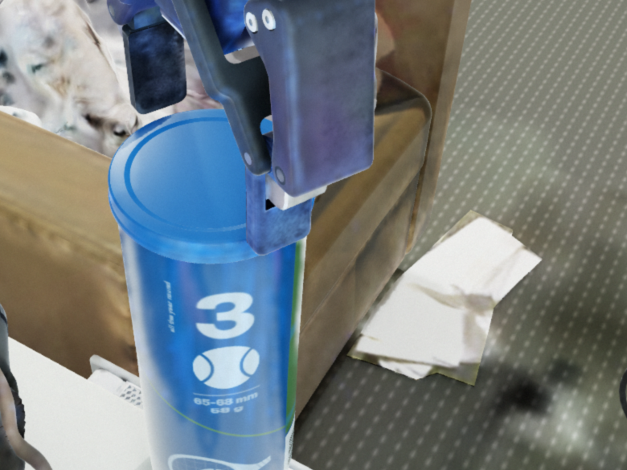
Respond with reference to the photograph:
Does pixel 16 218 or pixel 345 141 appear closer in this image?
pixel 345 141

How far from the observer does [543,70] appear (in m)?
2.165

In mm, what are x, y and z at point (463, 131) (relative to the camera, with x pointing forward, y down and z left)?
(1985, -224, -323)

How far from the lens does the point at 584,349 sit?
1.572 m

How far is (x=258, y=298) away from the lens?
34.6 centimetres

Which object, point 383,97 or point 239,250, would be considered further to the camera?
point 383,97

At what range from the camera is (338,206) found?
44.98 inches

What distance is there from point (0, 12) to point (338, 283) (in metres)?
0.550

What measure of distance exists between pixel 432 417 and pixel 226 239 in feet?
3.919

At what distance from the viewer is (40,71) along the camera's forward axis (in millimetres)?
1004

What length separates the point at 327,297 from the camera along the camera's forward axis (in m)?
1.225

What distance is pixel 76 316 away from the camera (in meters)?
0.797

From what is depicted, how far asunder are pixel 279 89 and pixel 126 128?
28.99 inches

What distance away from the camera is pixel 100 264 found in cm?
72.3

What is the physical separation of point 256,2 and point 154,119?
0.826m

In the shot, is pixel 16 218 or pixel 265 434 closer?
pixel 265 434

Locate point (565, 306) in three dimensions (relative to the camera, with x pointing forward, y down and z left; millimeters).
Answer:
(1639, 127, -446)
